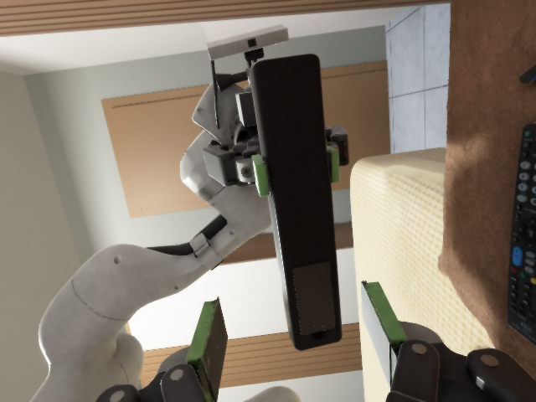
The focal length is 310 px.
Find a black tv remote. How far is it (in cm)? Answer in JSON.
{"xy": [300, 191], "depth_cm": 21.3}
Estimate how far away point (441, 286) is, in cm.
60.0
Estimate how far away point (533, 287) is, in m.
0.27
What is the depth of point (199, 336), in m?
0.12
